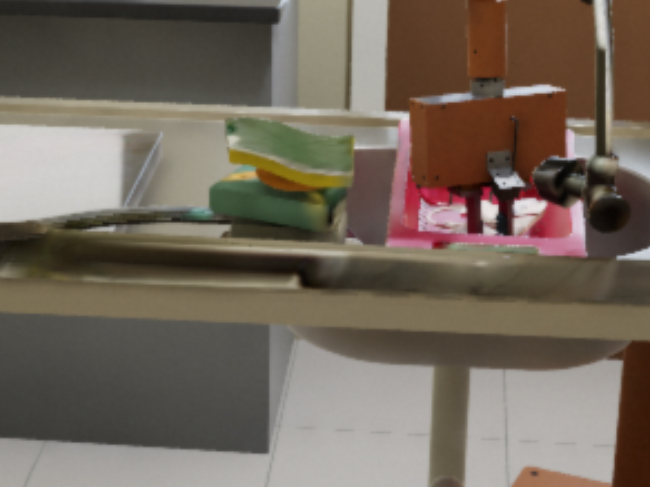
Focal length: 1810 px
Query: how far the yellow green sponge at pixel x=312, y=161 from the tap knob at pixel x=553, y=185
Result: 23 centimetres
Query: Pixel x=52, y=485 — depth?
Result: 331 centimetres
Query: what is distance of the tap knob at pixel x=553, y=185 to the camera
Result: 172 centimetres
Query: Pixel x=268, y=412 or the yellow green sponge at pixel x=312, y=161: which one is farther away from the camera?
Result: Pixel x=268, y=412
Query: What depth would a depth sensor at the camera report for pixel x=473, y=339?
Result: 187 centimetres
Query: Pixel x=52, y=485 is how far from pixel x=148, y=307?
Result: 167 centimetres
